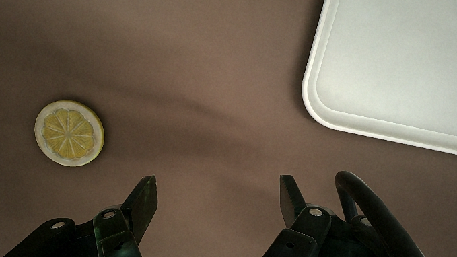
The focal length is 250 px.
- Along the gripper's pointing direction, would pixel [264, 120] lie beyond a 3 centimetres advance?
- Yes.
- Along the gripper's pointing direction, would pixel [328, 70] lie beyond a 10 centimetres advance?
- No.
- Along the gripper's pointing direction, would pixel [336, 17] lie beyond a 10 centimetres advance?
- No.
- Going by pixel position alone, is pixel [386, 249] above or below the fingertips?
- Below.
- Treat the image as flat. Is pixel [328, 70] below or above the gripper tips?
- Above.
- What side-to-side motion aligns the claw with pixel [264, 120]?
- Right by 3 centimetres.
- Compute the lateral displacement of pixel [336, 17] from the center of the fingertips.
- Right by 8 centimetres.
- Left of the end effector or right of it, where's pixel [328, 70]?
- Right.
